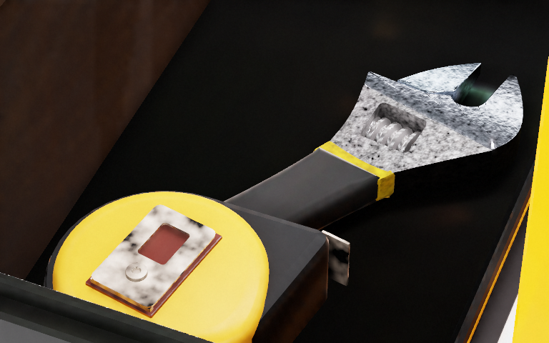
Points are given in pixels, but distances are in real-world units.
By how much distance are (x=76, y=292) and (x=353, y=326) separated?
0.094 meters

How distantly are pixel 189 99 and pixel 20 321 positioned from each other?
0.255 meters

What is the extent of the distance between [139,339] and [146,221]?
14.8cm

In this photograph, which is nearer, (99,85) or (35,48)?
(35,48)

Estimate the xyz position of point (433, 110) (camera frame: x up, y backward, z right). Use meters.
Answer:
(0.019, -0.575, 0.050)

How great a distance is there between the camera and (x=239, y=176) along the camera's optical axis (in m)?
0.575

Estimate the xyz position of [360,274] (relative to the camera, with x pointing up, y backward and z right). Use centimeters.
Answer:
(-3.1, -54.7, 2.6)

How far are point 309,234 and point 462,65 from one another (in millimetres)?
122

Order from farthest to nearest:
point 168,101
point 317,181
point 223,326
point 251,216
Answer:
point 168,101, point 317,181, point 251,216, point 223,326

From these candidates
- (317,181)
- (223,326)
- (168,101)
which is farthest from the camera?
(168,101)

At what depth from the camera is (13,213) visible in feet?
1.716

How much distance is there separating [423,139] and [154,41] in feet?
0.313

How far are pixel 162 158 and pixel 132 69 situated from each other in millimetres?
30

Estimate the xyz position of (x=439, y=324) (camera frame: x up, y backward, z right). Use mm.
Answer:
(-45, -534, 48)

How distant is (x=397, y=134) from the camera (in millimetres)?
570

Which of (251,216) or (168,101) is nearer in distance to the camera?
(251,216)

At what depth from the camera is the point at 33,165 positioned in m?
0.528

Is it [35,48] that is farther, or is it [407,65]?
[407,65]

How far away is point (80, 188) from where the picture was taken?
567 mm

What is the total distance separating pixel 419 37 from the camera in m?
0.622

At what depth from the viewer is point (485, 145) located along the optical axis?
565 mm

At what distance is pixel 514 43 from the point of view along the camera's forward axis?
2.037ft

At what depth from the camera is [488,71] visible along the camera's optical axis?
61.1 cm
